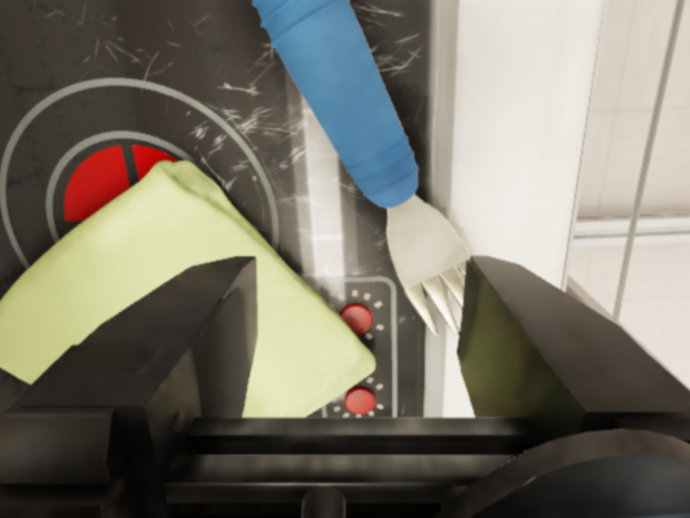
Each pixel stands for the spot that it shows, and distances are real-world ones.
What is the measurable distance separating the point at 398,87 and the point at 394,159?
0.023 meters

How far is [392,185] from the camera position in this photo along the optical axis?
0.433 ft

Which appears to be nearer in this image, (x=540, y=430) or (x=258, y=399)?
(x=540, y=430)

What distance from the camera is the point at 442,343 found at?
169mm

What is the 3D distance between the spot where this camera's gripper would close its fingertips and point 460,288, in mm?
72

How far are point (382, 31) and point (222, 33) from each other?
0.149ft

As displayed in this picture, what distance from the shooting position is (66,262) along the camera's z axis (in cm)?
14.6

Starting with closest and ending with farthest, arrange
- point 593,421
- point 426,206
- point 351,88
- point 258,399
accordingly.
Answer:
point 593,421 < point 351,88 < point 426,206 < point 258,399

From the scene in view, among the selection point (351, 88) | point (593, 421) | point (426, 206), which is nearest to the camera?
point (593, 421)

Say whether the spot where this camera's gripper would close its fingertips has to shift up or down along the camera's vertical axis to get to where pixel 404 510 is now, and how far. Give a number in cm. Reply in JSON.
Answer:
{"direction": "down", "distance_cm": 2.0}

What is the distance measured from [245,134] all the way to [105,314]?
0.077 metres

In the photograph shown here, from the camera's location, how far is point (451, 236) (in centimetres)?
14.9

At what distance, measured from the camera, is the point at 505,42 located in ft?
0.438

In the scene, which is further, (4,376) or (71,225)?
(4,376)

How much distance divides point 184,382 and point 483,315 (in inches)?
1.95

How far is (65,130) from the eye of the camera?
0.140 metres

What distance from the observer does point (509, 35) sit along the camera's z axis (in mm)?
133

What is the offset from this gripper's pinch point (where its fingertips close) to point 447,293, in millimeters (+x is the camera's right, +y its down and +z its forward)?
(34, 2, 67)

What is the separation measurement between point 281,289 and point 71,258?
2.66 inches

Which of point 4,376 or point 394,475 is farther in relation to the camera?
point 4,376

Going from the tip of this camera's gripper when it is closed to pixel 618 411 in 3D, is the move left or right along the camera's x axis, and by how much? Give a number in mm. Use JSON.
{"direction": "right", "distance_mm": 25}

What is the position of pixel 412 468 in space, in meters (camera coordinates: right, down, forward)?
(0.008, 0.023, 0.051)

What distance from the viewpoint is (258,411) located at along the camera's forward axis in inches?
6.68

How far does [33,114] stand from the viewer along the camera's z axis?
0.452 ft

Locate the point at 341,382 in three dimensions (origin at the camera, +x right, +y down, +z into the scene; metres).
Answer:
(-0.001, 0.044, 0.163)

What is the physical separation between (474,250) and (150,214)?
107mm

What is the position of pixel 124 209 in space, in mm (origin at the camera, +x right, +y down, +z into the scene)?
(-67, -15, 140)
